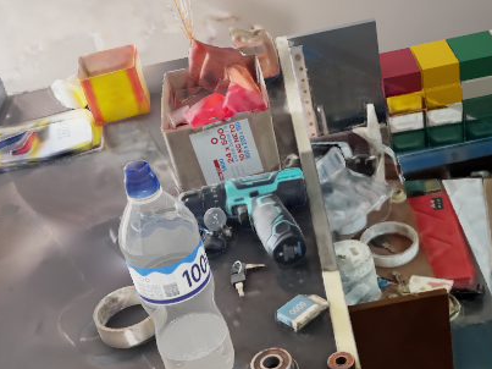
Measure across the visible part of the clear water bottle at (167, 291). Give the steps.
True size ~ 8.1 cm
Endpoints: (139, 300), (213, 278)
Size in the image = sqrt((213 - 139)**2 + (300 - 278)**2) = 77 px
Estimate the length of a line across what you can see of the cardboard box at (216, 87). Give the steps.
True size ~ 17.0 cm
Endpoints: (162, 98), (263, 78)
Size in the image = sqrt((263 - 162)**2 + (98 - 78)**2) = 103 px
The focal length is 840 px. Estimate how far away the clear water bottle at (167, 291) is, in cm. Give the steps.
Depth = focal length * true size / size in the image = 840 * 8.1 / 77 = 88.4 cm
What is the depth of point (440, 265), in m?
1.327
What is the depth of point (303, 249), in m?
1.087
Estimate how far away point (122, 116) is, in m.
1.538
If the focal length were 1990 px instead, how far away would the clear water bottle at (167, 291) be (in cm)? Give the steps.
Depth = focal length * true size / size in the image = 1990 * 8.1 / 77 = 209.3 cm
